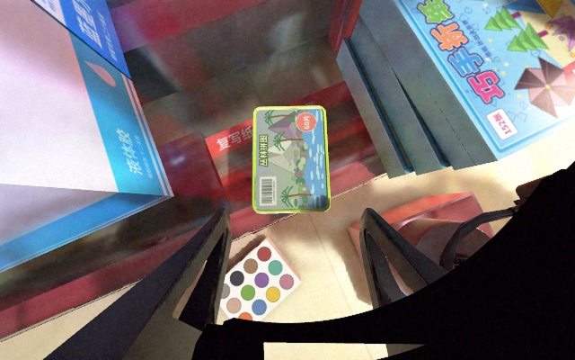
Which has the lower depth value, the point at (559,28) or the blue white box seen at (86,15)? point at (559,28)
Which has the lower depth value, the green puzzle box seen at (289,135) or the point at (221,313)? green puzzle box seen at (289,135)
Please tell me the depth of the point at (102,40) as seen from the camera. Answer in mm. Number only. 169
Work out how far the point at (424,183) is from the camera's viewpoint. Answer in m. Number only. 0.339
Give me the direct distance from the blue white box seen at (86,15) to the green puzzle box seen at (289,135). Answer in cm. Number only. 20.8
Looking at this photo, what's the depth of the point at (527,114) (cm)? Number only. 9.9
